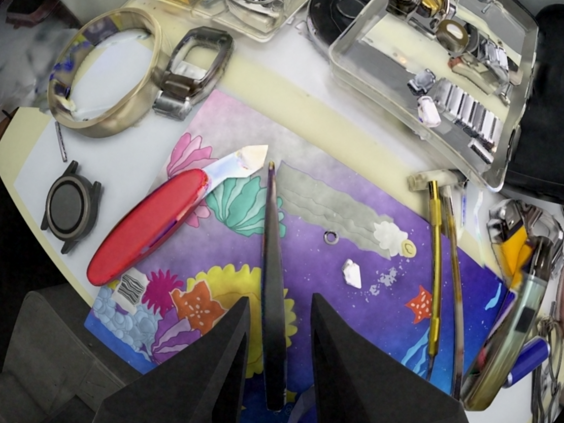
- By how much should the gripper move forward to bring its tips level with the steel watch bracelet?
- approximately 5.0 cm
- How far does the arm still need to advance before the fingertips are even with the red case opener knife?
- approximately 2.9 cm
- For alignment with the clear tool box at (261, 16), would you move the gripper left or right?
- left
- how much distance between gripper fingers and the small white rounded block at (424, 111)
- approximately 11.4 cm
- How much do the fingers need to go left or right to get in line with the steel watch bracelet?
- right: 9.1 cm
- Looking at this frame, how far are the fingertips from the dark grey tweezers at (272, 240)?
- approximately 3.0 cm
